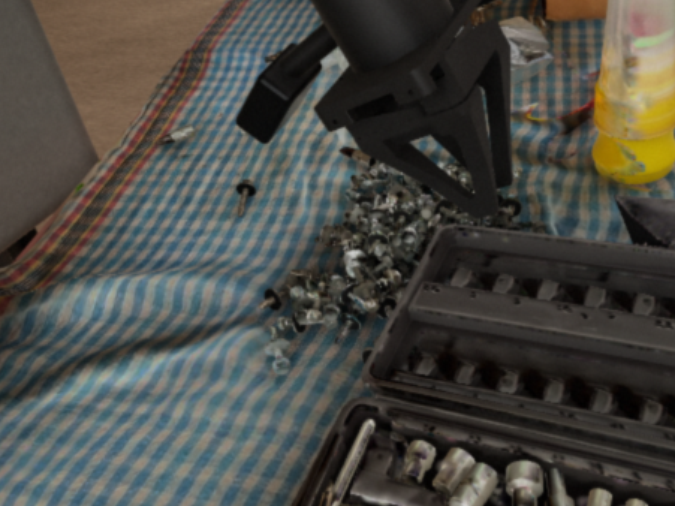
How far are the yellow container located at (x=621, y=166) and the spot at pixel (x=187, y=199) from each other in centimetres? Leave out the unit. 30.6
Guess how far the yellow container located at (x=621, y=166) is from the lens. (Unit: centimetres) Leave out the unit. 53.7
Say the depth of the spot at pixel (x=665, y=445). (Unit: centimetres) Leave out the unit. 35.8
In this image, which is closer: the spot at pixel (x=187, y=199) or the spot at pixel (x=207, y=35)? spot at pixel (x=187, y=199)
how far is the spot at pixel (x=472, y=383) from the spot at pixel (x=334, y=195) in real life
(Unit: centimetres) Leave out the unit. 22.0
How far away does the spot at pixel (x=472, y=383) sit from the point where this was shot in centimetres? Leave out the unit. 41.4
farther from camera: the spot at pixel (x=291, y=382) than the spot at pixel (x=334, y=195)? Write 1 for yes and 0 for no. 0
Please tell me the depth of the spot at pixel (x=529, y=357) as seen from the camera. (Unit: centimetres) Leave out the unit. 42.4
